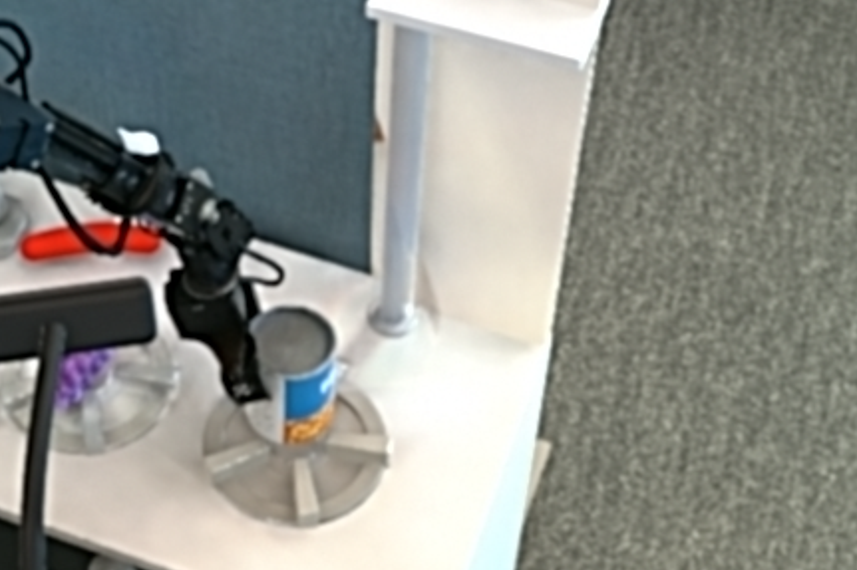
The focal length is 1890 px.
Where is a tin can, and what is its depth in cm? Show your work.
Position in the image: (291, 330)
Edges: (289, 444), (293, 303)
Apparent size = sqrt((293 - 289)**2 + (444 - 303)**2) = 141 px
True size ~ 10.0 cm
Depth = focal length * true size / apparent size = 1890 * 10.0 / 141 = 134.0 cm
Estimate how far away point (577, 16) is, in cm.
115.7
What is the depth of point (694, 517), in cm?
187.6
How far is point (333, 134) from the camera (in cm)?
141.5
